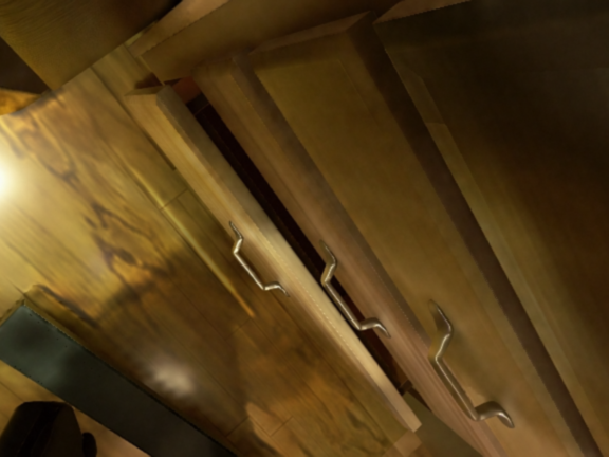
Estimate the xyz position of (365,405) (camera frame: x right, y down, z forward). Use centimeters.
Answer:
(12.4, 36.1, 111.5)

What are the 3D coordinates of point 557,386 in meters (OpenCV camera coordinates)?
(0.138, 0.086, 0.296)

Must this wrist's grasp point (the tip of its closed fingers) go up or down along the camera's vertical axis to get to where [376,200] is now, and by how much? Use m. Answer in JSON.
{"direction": "up", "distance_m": 0.041}

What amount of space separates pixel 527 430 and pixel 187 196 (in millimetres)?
648

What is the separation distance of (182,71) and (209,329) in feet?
1.651

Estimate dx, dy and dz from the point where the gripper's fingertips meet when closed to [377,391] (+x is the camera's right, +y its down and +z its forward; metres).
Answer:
(0.076, 0.162, 0.531)

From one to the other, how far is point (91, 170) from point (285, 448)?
0.630 metres

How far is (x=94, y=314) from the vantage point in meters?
0.867

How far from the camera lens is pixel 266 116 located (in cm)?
36.8

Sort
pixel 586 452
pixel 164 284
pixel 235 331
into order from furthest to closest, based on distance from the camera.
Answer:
pixel 235 331 > pixel 164 284 > pixel 586 452

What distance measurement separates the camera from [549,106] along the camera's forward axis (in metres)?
0.138

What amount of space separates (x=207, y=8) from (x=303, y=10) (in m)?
0.151

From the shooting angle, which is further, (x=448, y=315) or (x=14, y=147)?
(x=14, y=147)

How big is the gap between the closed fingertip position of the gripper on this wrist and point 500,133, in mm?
98

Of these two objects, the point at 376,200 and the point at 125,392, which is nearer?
the point at 376,200

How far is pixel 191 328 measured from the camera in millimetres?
935

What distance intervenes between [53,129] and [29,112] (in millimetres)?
37

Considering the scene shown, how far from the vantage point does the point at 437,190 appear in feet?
0.779

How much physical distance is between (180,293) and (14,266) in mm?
247

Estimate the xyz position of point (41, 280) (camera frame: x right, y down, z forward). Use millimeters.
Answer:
(-392, 78, 827)

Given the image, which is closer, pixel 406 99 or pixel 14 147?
pixel 406 99

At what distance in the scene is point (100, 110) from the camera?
0.809 meters

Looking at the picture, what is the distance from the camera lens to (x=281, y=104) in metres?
0.314

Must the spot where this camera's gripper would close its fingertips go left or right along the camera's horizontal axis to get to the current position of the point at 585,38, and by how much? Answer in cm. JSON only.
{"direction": "right", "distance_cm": 5.1}

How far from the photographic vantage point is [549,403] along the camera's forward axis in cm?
30.0

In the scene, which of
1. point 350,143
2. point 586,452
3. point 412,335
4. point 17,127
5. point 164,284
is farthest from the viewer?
point 164,284

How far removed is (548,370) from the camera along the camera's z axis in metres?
0.290
